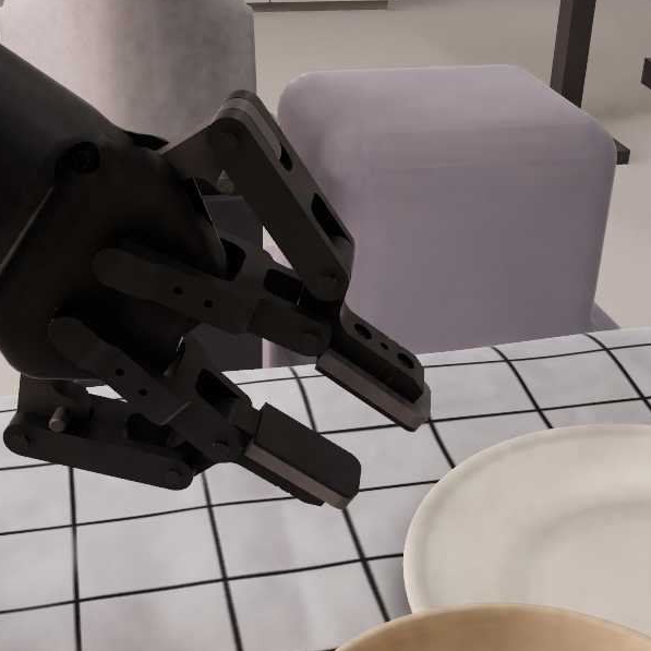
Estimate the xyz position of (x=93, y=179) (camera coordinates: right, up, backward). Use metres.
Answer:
(-0.062, 0.039, -0.310)

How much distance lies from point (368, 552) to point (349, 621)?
1.36 inches

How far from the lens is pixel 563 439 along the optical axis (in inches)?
17.02

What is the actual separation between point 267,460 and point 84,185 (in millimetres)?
99

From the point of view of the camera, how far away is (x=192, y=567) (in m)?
0.382

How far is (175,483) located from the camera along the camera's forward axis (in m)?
0.353

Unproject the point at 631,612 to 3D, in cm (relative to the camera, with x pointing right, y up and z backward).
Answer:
(9.9, -9.3, -36.4)

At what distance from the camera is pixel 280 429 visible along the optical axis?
1.175 ft

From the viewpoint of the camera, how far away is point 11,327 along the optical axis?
0.335 m

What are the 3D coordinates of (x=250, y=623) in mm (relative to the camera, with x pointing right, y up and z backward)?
(-24, -94, -360)

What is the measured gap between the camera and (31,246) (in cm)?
32.1

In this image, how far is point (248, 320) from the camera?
1.057ft

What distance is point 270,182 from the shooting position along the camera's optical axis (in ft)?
0.999

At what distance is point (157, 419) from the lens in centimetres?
33.8

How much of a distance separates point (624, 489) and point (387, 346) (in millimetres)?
131
